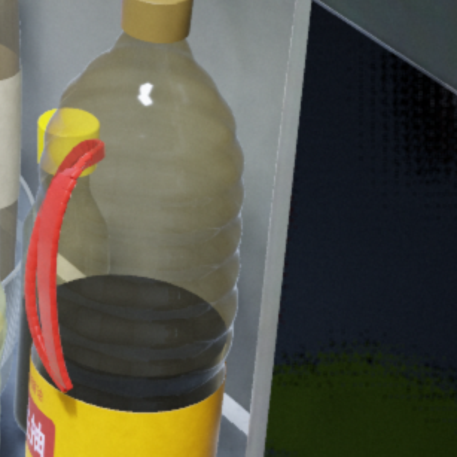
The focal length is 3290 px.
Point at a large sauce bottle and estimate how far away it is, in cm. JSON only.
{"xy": [134, 381], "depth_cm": 138.1}
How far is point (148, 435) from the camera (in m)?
1.391
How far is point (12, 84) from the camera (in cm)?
155.0
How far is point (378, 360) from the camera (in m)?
1.269
